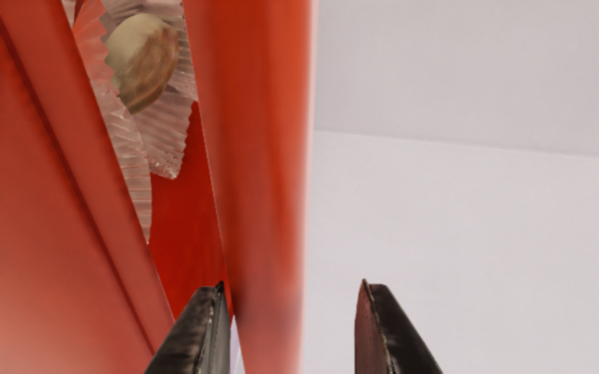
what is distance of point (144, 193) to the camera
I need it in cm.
18.4 centimeters
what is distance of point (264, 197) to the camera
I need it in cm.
7.6 centimeters
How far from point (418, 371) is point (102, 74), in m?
0.124 meters
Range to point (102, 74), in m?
0.160 meters
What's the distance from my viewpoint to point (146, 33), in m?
0.189 meters
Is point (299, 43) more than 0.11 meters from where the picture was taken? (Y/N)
N
